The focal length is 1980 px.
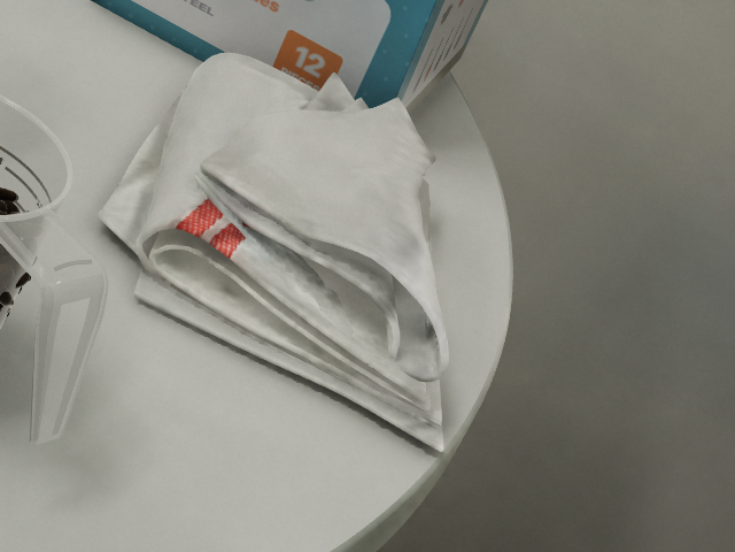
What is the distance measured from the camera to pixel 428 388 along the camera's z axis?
0.773m

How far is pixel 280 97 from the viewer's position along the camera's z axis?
881mm

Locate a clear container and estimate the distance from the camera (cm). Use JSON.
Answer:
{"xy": [23, 158], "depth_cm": 68.7}

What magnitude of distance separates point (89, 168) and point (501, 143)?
650 mm

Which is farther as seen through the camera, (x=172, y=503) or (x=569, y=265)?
(x=569, y=265)

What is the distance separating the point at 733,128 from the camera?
137.9cm

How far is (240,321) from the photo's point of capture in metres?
0.771

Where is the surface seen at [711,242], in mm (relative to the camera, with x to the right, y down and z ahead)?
(246, -24, 1418)

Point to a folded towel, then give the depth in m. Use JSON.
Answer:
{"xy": [237, 280], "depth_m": 0.764}

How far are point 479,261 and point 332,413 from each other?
16.5cm

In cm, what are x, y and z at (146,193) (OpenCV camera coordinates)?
(-9.2, -3.4, 82.4)

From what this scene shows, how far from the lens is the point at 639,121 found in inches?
55.20

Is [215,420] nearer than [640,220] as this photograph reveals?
Yes

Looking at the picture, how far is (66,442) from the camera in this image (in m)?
0.687

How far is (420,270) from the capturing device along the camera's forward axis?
0.771m

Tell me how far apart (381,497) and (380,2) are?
0.271m

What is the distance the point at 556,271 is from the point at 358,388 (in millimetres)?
716

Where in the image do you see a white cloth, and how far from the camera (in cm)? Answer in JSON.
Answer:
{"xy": [325, 175], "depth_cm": 79.2}

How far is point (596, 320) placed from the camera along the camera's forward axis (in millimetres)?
1475
